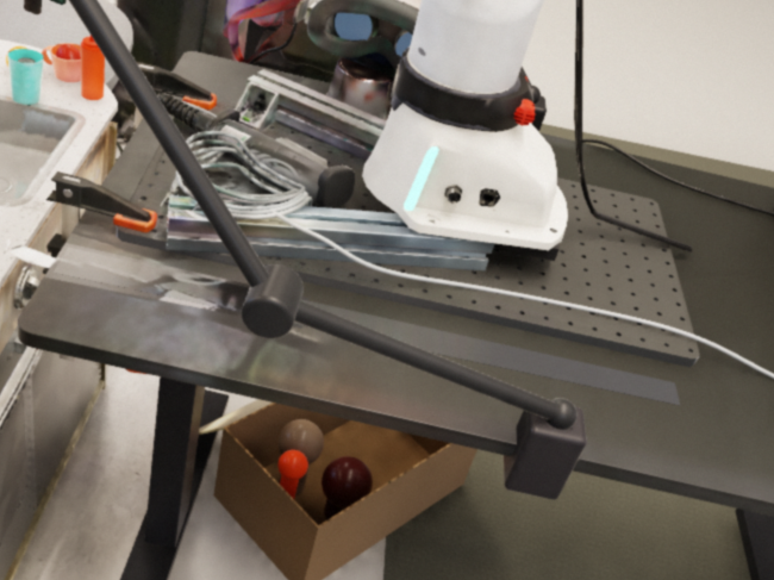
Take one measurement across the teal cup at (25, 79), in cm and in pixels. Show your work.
Physical size ≈ 7.9 cm
Opposite edges: (25, 49), (25, 104)
Size in pixels = 104 - 49 = 55 px
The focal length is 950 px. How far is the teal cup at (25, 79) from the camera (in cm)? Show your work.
Depth = focal length * physical size / size in pixels = 950 * 7.9 / 55 = 136.5 cm
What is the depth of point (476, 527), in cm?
163.6
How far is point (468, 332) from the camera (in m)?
0.934
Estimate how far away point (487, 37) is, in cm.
86.2
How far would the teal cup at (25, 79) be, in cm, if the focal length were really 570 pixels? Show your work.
Depth = focal length * physical size / size in pixels = 570 * 7.9 / 55 = 81.9 cm
